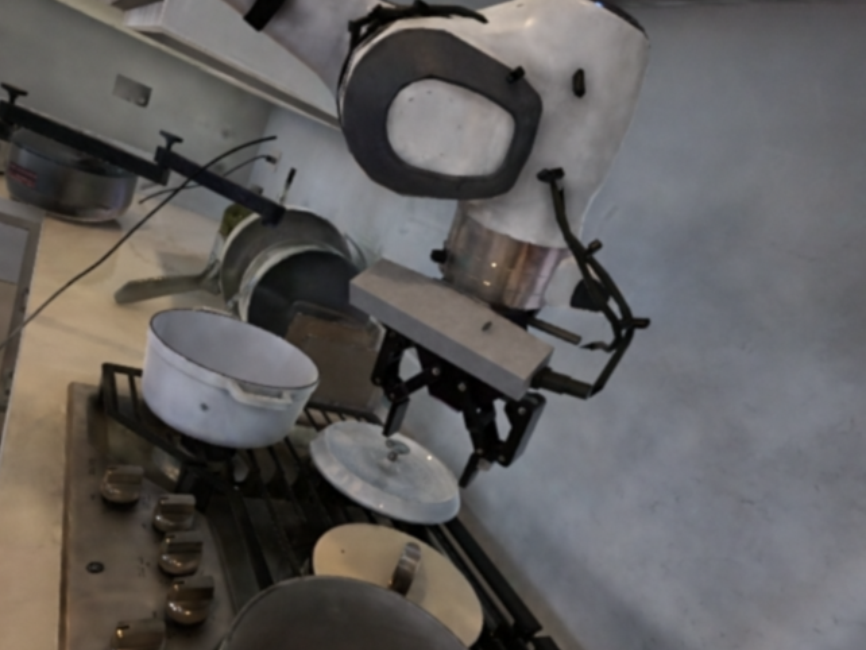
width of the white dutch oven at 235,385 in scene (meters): 0.211
